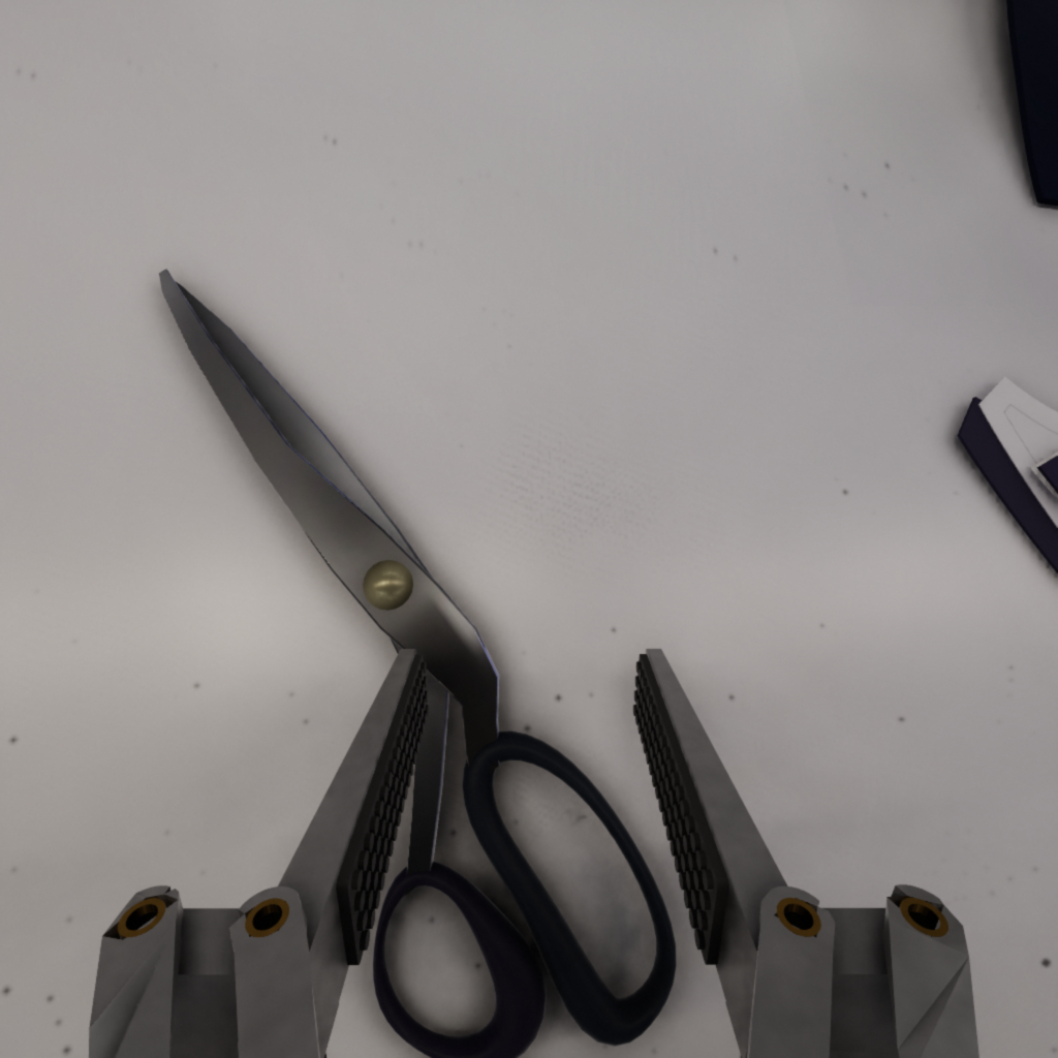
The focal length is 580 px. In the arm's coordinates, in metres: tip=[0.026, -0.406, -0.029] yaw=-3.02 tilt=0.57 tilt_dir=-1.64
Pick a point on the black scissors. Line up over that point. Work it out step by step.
Black scissors: at (363, 523)
Spot straight below the gripper: (520, 673)
Offset right in the picture ≈ -0.054 m
Offset up in the picture ≈ 0.049 m
Picture right, in the arm's axes = (cos(yaw), sin(yaw)) = (cos(-3.02), sin(-3.02)) = (-0.993, -0.121)
Picture up, in the arm's axes = (-sin(yaw), cos(yaw)) = (0.121, -0.993)
Move = offset right * picture right + offset up * picture up = -0.054 * (-0.993, -0.121) + 0.049 * (0.121, -0.993) = (0.060, -0.042) m
Goal = tip + move = (0.026, -0.406) + (0.060, -0.042) = (0.086, -0.448) m
Distance to move = sqrt(0.060^2 + (-0.042)^2) = 0.073 m
Lined up before the move (within 0.02 m)? 0.073 >= 0.02, so no
